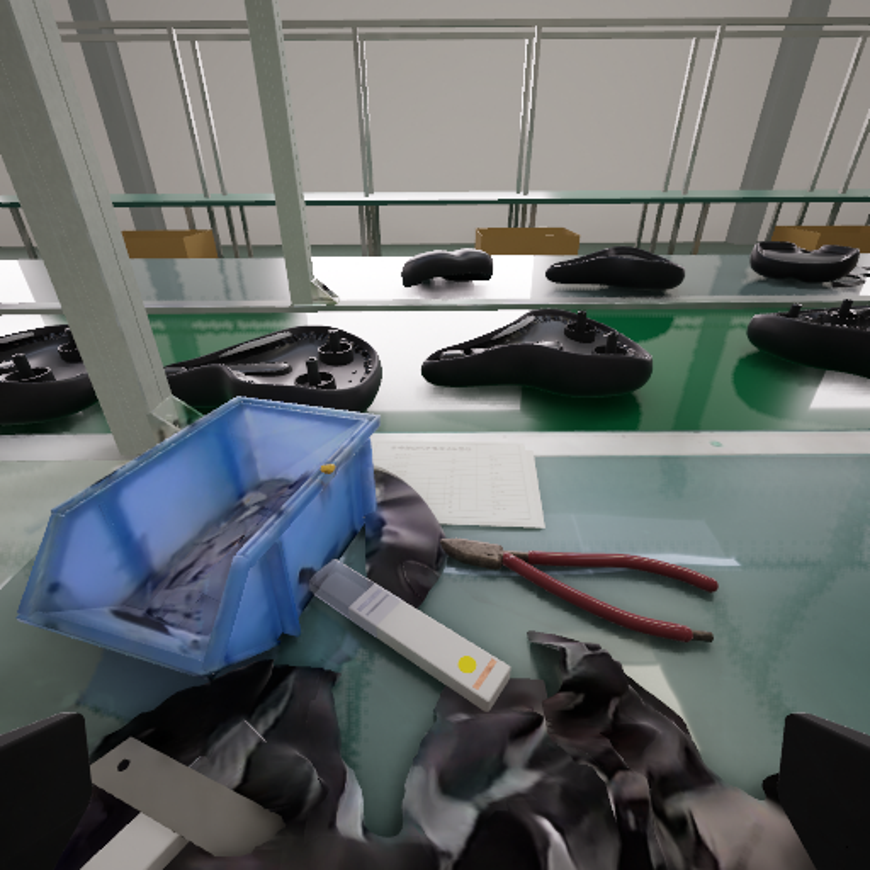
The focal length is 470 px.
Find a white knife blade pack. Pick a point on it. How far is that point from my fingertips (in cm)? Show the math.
Where the fingertips would meet: pixel (434, 753), depth: about 6.7 cm
White knife blade pack: pixel (457, 653), depth: about 23.4 cm
Ahead = object depth - fingertip depth = 23.4 - 6.7 = 16.7 cm
Right of the fingertips: about 1.1 cm
Down from the fingertips: about 6.3 cm
Total distance = sqrt(ahead^2 + right^2 + down^2) = sqrt(16.7^2 + 1.1^2 + 6.3^2) = 17.9 cm
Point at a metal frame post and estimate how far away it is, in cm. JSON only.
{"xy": [89, 231], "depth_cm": 32.8}
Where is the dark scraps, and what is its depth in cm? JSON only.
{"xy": [663, 753], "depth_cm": 19.1}
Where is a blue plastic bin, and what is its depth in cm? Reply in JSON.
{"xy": [322, 485], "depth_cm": 25.6}
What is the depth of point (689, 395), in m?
0.549
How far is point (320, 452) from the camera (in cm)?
34.1
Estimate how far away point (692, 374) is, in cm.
60.2
